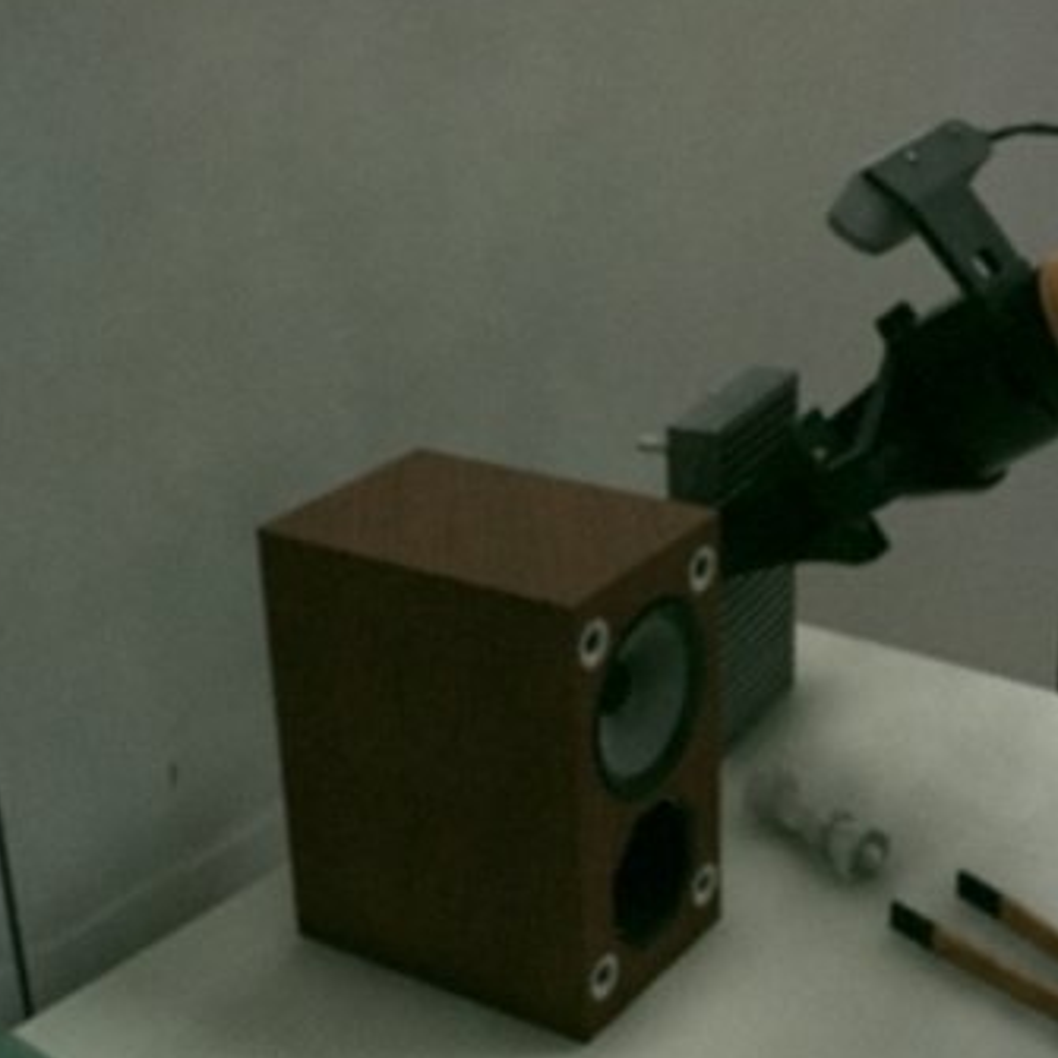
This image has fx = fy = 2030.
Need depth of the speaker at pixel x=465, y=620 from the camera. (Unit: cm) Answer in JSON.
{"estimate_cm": 60.1}
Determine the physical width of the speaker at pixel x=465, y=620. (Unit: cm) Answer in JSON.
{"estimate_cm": 14.5}
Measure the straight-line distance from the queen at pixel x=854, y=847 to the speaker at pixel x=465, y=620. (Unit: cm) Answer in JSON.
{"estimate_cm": 18.8}
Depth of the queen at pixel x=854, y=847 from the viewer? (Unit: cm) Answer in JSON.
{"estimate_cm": 70.8}
